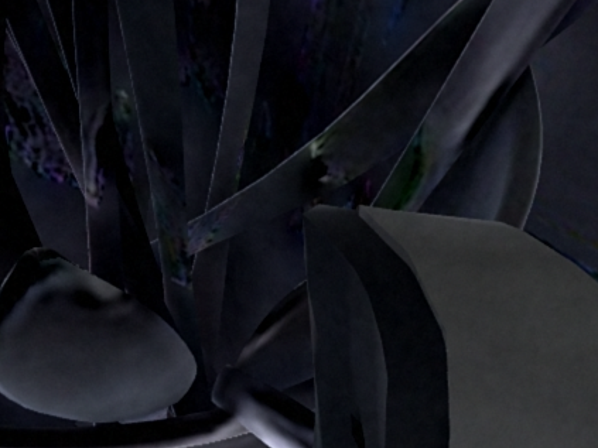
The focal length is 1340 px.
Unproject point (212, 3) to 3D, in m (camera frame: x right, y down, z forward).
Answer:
(-0.017, -0.043, 0.259)

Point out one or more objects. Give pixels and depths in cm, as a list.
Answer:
- metal utensil (103, 370): 8.8 cm

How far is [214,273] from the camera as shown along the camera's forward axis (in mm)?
277

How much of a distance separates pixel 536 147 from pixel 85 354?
0.387ft

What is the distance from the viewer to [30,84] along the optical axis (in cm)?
27.3

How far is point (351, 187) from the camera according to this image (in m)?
0.254

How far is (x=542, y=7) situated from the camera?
191 mm

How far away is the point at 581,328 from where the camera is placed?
6.5 cm

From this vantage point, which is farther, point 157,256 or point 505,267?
point 157,256

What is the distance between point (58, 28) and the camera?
0.211 m

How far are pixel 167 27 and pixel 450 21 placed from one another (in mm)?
50

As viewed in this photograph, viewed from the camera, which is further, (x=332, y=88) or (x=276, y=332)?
(x=332, y=88)

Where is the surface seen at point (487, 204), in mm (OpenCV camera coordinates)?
(27, -3, 195)

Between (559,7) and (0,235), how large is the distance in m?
0.093

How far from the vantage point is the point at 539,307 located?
0.067 meters

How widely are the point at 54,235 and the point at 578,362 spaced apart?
245 millimetres

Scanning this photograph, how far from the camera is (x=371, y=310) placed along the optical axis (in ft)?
0.221
